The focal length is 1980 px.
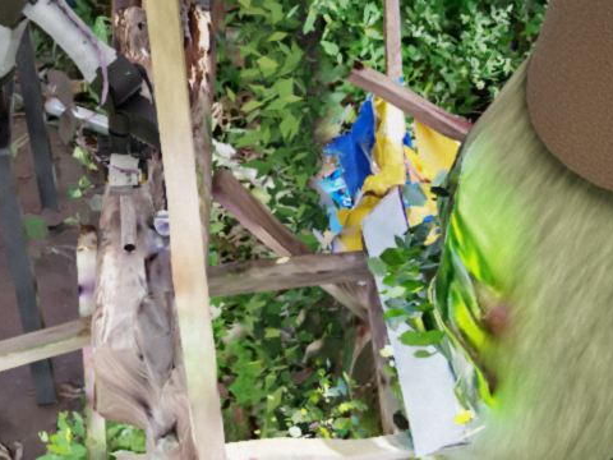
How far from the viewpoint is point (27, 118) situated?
4.66m

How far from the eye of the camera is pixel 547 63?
2882 millimetres

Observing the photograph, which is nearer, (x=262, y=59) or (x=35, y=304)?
(x=35, y=304)

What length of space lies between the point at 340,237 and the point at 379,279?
1.481 feet

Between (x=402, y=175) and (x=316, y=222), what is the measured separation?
0.73 m

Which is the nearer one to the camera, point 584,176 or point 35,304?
point 584,176

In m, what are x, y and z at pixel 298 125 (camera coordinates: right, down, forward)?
(-0.020, -0.256, 4.872)

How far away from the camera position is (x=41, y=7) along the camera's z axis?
354.0 cm

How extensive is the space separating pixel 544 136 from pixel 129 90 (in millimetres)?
917

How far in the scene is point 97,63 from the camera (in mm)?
3546

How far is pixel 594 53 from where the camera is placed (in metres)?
2.75

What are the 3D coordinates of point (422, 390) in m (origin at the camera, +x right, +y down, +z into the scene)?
(0.211, 0.293, 3.629)

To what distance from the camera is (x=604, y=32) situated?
2705 millimetres

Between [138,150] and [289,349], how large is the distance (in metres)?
0.81

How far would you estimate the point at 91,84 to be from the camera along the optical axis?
357.9 centimetres

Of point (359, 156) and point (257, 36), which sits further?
point (257, 36)

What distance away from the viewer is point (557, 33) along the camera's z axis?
282.3 centimetres

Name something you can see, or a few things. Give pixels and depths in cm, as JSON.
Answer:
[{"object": "long grey pipe", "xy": [128, 212], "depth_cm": 368.4}]
